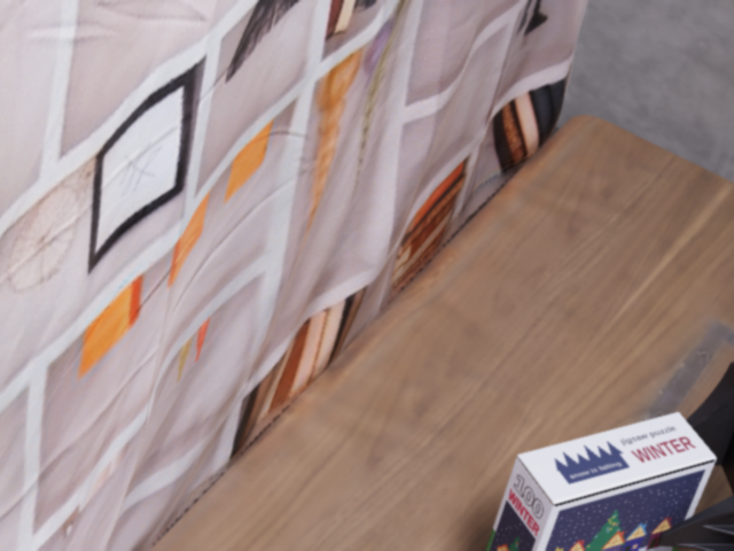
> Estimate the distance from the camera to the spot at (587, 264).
205 centimetres.
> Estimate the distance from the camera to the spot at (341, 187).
172 centimetres.
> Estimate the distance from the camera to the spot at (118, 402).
140 centimetres.
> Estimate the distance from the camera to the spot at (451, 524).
176 centimetres.
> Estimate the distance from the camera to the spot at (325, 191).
165 centimetres.
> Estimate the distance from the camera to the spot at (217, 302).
157 centimetres.
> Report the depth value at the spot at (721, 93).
Roughly 217 centimetres.
